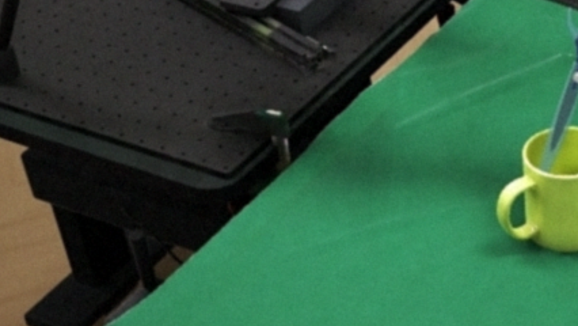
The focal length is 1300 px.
[request] Tell me the distance from the camera to the spot at pixel (525, 117).
[reply] 1.47 m
[request] Tell me the distance from the camera to the spot at pixel (248, 154).
[reply] 1.47 m
[request] Tell me the distance from the camera to the yellow green mug at (562, 203).
[reply] 1.23 m
[request] Tell me the distance from the camera to the spot at pixel (3, 287).
[reply] 2.52 m
